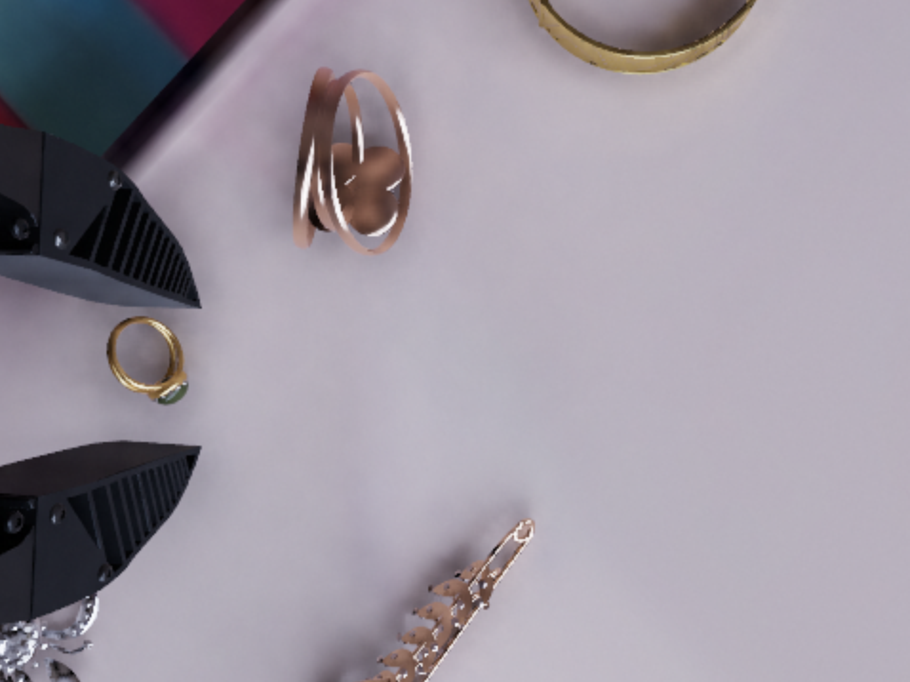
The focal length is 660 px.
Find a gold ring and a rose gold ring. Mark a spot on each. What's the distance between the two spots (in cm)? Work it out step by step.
Gold ring: pixel (168, 391), depth ≈ 17.8 cm
Rose gold ring: pixel (372, 210), depth ≈ 17.0 cm
Gap across the image ≈ 7.3 cm
Depth gap = 17.8 − 17.0 = 0.8 cm
Distance = √(gap across the image² + depth gap²) = √(7.3² + 0.8²) = 7.3 cm
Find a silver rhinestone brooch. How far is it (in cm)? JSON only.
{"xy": [10, 652], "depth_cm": 18.5}
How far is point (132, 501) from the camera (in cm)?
14.7
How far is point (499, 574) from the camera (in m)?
0.174
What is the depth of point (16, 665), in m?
0.186
